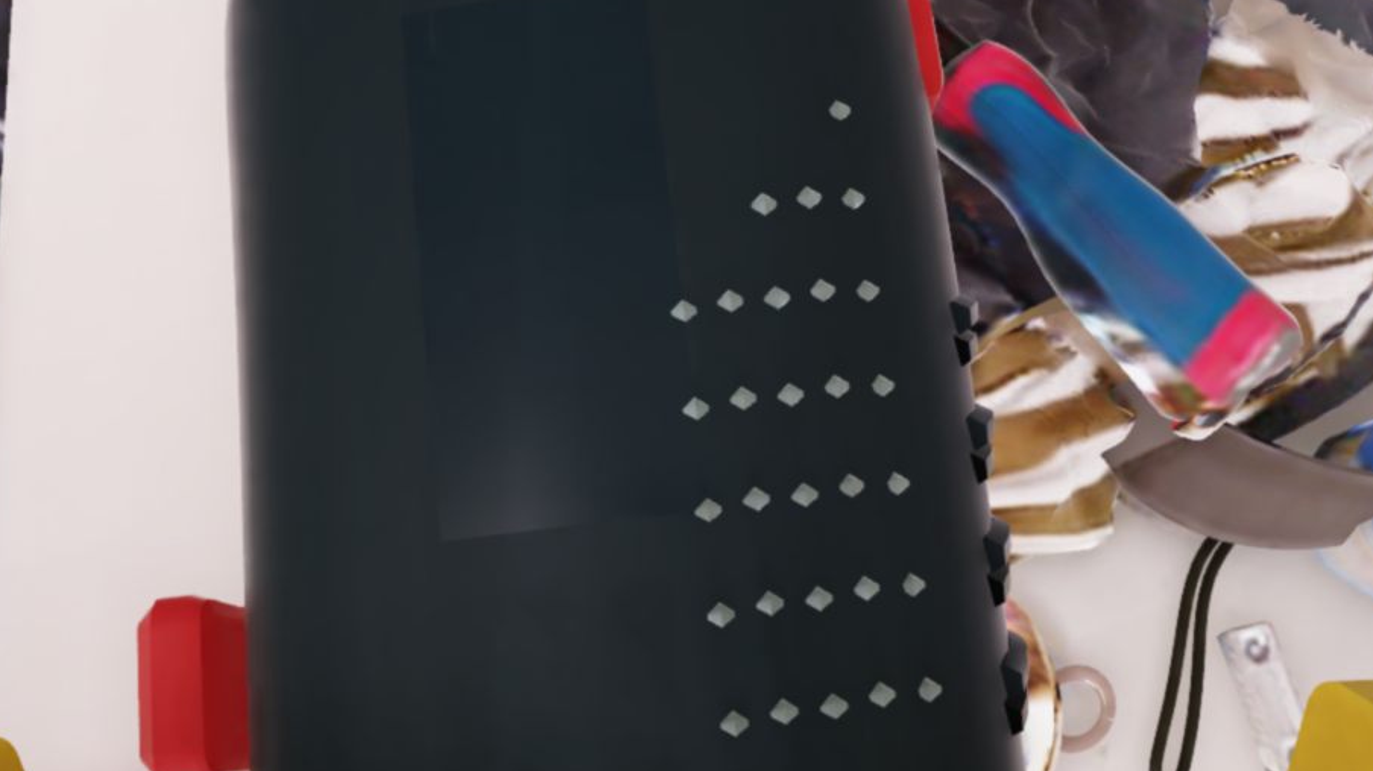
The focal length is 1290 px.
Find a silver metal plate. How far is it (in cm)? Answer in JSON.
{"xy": [1265, 718], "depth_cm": 38.2}
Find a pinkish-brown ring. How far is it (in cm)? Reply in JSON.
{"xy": [1065, 676], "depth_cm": 37.8}
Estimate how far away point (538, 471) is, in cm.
10.6
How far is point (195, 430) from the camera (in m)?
0.159
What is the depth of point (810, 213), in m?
0.112
